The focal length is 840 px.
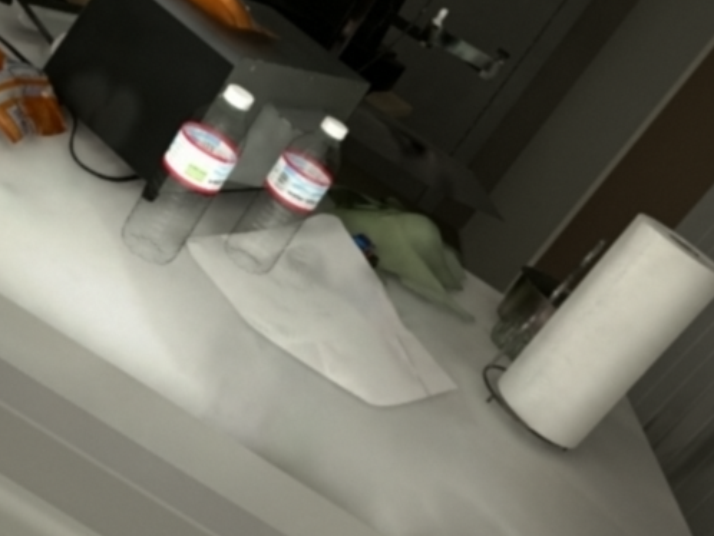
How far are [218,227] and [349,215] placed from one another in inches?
10.34

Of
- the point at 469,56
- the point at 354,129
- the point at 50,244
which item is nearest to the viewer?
the point at 50,244

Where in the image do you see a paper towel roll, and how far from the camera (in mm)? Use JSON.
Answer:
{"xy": [627, 287], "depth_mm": 973}

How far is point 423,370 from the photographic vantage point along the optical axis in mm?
1008

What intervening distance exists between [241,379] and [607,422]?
68.9 cm

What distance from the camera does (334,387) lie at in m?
0.86

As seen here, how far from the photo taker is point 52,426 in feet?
1.53

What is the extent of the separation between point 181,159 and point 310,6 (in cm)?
160.5

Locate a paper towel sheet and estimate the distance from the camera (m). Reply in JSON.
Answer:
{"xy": [382, 360], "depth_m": 0.953}

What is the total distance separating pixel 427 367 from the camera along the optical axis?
1023 millimetres

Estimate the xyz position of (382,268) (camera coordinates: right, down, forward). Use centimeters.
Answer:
(3.5, 0.1, 121.3)

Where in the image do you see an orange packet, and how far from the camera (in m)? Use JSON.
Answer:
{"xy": [10, 89], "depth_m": 0.842}

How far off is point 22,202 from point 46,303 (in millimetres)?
149

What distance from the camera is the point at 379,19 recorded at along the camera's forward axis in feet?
5.63

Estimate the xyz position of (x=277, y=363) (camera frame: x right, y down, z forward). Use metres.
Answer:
(-0.079, 0.093, 0.829)

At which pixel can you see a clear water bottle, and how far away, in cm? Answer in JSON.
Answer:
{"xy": [210, 129], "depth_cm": 77.1}

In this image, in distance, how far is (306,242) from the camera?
105.4cm

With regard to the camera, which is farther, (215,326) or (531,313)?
(531,313)

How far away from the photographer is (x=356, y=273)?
1.07 meters

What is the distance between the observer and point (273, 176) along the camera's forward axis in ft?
2.98

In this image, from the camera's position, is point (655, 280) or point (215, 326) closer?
point (215, 326)
